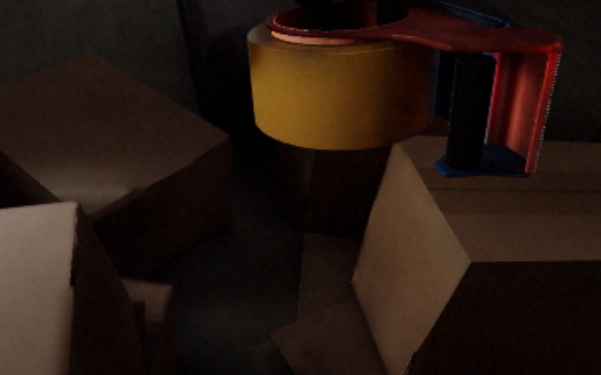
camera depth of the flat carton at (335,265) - 567 mm
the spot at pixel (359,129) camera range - 257 mm
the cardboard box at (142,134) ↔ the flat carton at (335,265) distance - 255 mm
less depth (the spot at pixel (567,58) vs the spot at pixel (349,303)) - the spot at pixel (349,303)
